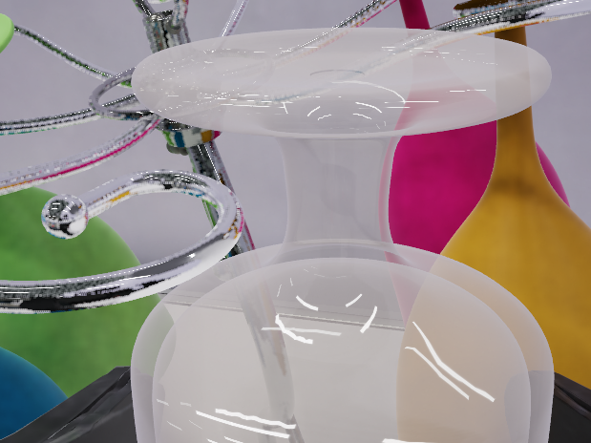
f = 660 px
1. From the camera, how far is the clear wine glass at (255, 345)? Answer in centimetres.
About 9.3 cm.
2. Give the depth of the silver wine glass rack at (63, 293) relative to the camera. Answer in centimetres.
About 8.3 cm.
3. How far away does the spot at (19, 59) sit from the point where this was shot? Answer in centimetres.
About 59.4 cm.
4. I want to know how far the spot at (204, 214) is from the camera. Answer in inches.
About 24.4 in.
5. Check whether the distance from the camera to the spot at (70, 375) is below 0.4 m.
Yes.
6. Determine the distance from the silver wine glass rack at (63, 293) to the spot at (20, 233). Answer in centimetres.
About 19.3 cm.
